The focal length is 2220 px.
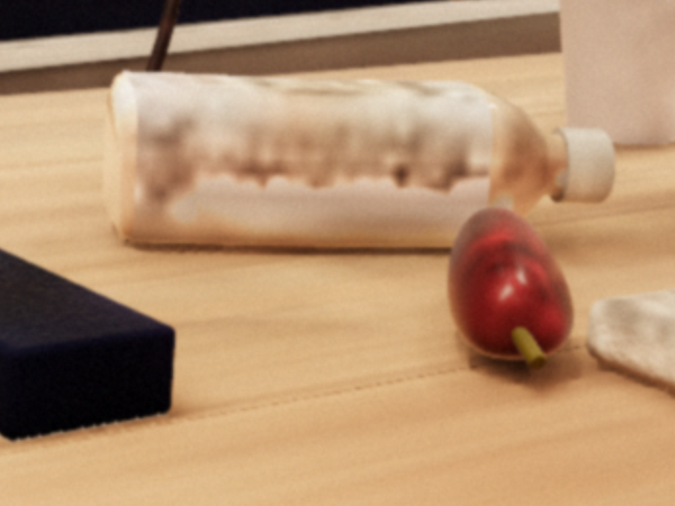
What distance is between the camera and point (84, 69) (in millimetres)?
1335

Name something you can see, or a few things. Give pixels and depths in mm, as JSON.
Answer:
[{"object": "cup", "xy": [629, 57], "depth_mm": 1129}, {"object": "bottle", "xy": [220, 174], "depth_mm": 865}]

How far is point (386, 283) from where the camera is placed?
853 millimetres

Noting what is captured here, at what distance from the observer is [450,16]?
1.61m

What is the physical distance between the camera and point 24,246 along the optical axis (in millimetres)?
864

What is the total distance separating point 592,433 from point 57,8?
87.6cm

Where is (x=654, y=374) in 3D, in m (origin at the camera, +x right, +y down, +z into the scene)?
(0.105, 0.040, 0.747)

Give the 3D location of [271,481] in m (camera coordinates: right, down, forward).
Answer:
(-0.019, 0.065, 0.636)

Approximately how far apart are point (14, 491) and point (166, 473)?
46mm

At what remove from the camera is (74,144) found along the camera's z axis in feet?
3.45

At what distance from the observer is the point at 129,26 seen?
61.22 inches

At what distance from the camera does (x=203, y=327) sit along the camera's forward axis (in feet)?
2.55

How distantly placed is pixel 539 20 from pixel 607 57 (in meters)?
0.52

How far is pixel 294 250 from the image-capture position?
89.0 cm
